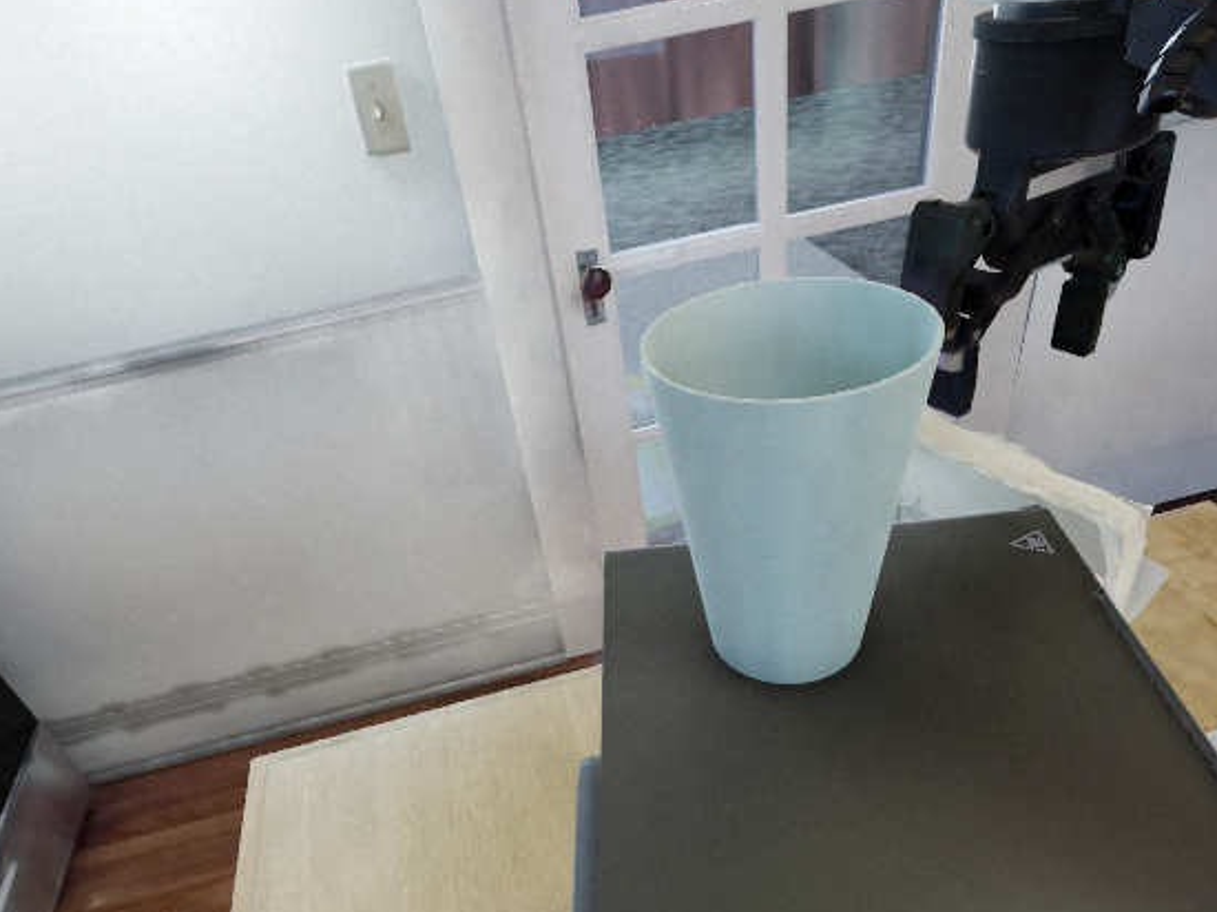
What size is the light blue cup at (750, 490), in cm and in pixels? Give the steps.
True size ~ 13.4 cm
Edge pixels: (711, 635), (809, 277)
Apparent size = sqrt((809 - 711)**2 + (635 - 277)**2) = 371 px
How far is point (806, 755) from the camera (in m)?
0.288
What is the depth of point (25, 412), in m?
1.375
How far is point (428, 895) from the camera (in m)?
0.498
